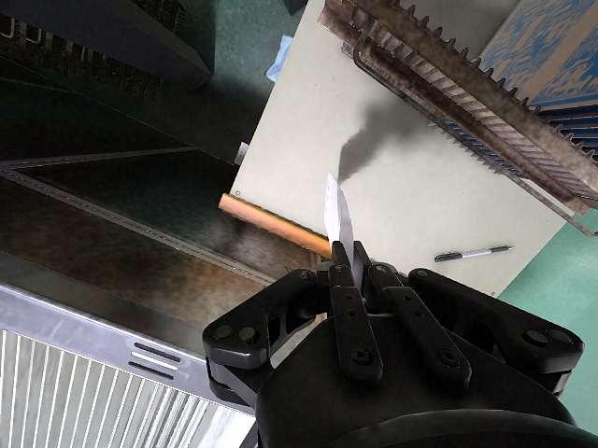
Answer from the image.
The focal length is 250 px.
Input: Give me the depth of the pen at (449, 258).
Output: Roughly 50.3 cm.
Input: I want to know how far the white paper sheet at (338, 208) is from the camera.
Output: It's roughly 21.3 cm from the lens.
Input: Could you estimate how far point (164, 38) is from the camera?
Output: I'd say 78.2 cm.
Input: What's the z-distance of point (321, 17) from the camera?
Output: Looks like 26.3 cm.
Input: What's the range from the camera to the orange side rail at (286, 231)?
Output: The orange side rail at (286, 231) sits about 48.7 cm away.
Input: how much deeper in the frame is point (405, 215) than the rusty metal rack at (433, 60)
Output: Approximately 27.8 cm.
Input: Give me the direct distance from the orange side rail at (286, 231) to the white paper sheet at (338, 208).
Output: Just about 28.1 cm.
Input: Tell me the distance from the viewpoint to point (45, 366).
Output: Roughly 29.3 cm from the viewpoint.
